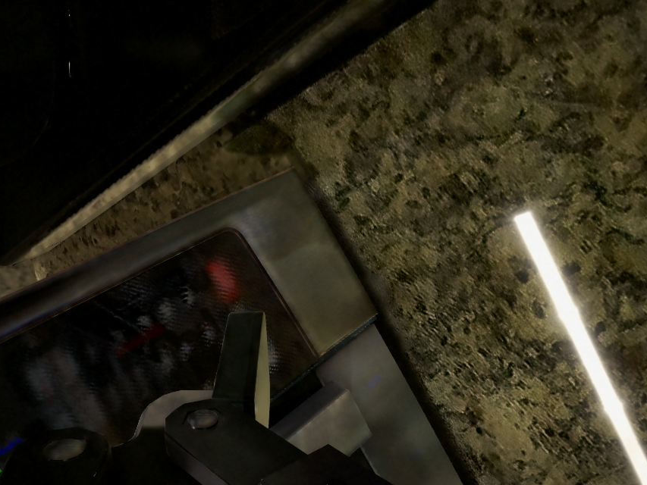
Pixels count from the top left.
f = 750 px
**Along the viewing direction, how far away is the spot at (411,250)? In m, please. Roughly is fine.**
0.42 m.

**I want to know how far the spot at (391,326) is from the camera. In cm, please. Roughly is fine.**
45 cm.

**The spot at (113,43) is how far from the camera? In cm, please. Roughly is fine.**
42 cm.

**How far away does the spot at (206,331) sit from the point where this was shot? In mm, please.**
345 mm.

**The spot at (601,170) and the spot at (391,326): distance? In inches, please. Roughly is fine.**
7 in.

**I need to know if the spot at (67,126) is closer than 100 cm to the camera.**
Yes.

